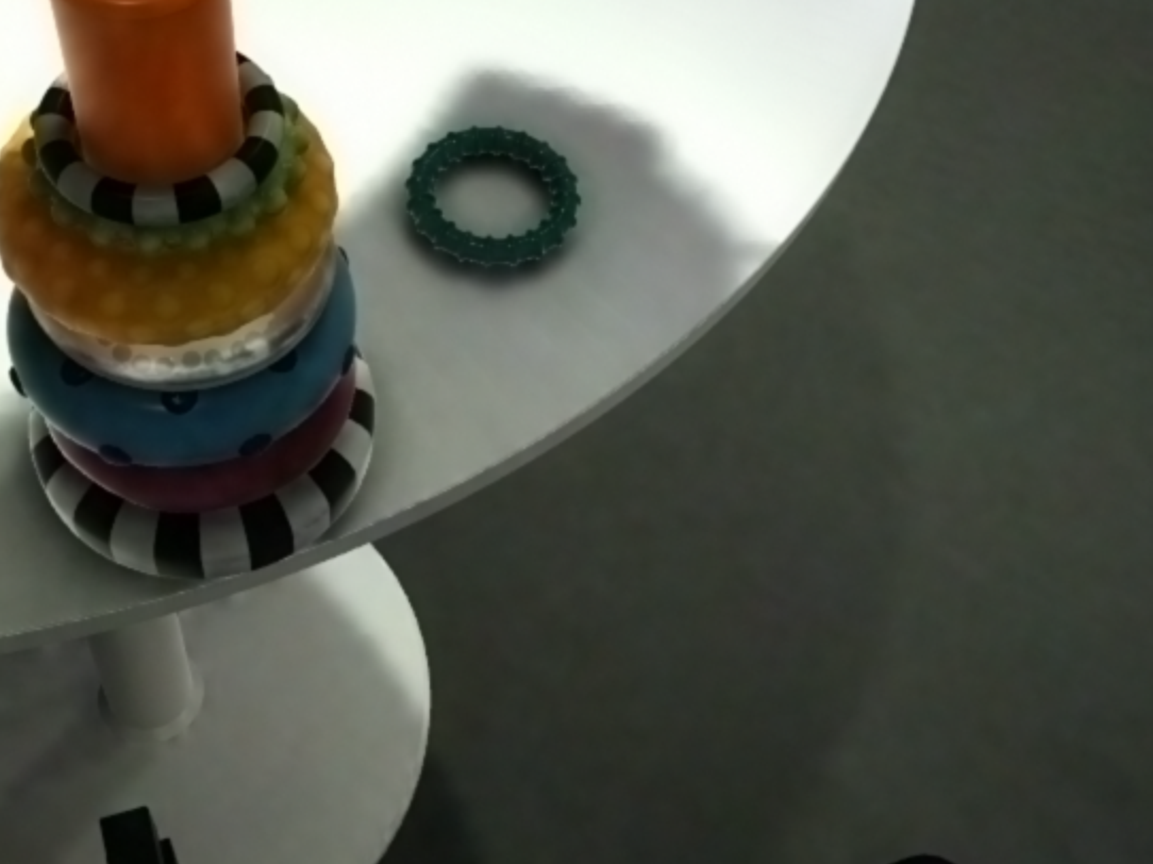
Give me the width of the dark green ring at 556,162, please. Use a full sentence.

The width across the dark green ring at 556,162 works out to 6.0 centimeters.

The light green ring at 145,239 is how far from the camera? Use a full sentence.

Along the camera's viewing axis, the light green ring at 145,239 is 34.5 centimeters out.

